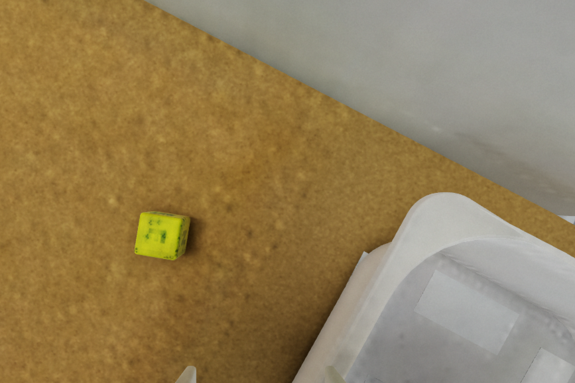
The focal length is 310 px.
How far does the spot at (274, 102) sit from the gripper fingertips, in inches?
The spot at (274, 102) is located 9.2 in from the end effector's fingertips.
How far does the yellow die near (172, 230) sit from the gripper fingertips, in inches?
The yellow die near (172, 230) is located 5.6 in from the end effector's fingertips.
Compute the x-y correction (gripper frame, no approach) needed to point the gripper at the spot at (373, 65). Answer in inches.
Aligning the claw with the spot at (373, 65) in the tool frame takes 3.1 in right and 7.4 in up.
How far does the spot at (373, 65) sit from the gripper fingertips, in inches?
The spot at (373, 65) is located 8.3 in from the end effector's fingertips.
